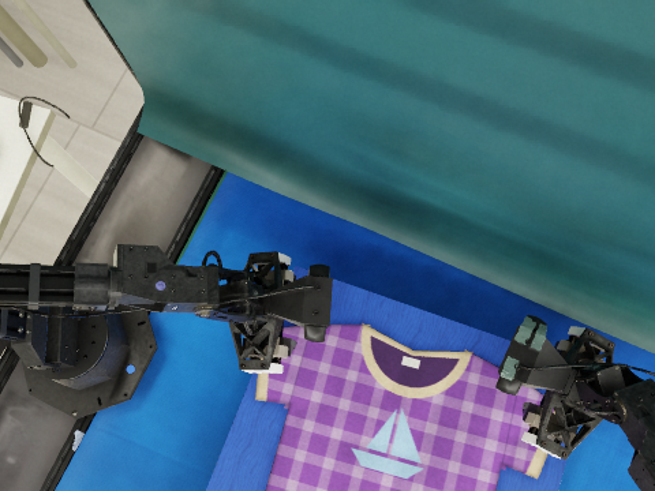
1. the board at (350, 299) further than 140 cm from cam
no
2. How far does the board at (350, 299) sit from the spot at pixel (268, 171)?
27.3 cm
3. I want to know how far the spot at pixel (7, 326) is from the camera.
Looks like 94.5 cm.
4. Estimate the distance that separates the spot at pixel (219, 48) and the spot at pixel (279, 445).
That's roughly 52.6 cm.
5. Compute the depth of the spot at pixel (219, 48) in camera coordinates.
Its depth is about 94.1 cm.
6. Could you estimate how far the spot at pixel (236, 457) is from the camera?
Maybe 102.0 cm.
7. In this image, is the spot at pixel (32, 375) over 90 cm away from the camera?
yes
